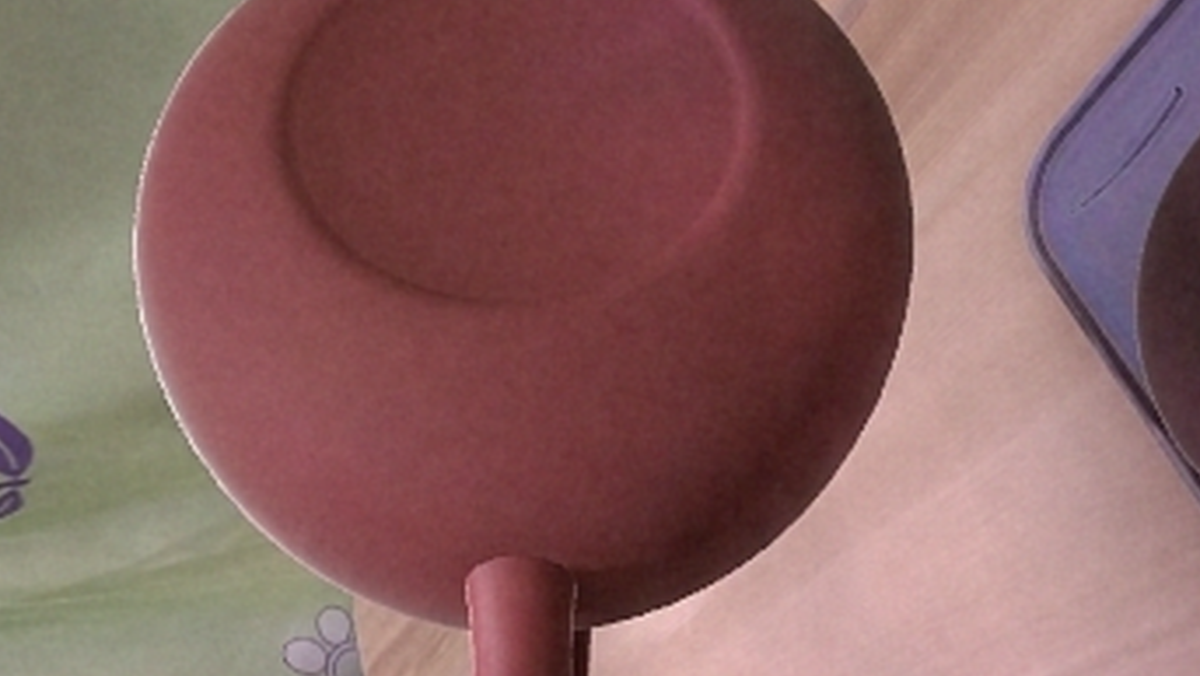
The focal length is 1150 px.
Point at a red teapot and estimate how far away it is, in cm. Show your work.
Location: (512, 169)
Opposite edges: (171, 98), (791, 524)
Size in the image = sqrt((791 - 171)^2 + (524 - 98)^2) = 752 px
Actual size ≈ 7.1 cm
Distance from the camera = focal length * actual size / size in the image = 1150 * 7.1 / 752 = 10.9 cm
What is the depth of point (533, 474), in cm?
9.5
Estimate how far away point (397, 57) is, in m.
0.11
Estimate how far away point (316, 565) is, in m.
0.11
